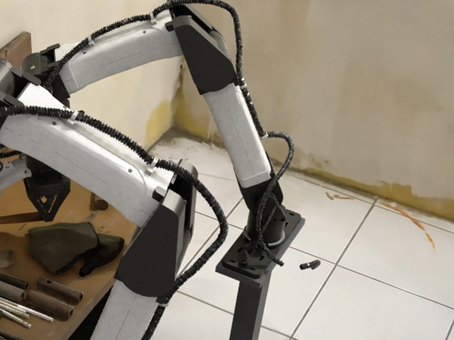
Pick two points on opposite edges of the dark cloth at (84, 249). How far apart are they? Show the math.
Actual size ≈ 15.2 cm
Endpoints: (29, 251), (122, 248)
Size in the image = sqrt((122 - 29)^2 + (251 - 248)^2) = 93 px
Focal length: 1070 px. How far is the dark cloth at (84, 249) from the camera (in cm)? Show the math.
Distance from the camera = focal length * actual size / size in the image = 1070 * 15.2 / 93 = 174.9 cm
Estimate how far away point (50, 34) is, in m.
2.129
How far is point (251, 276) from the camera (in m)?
1.743
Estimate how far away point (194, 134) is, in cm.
291.8
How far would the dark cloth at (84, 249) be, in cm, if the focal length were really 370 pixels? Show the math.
Distance from the camera = focal length * actual size / size in the image = 370 * 15.2 / 93 = 60.5 cm
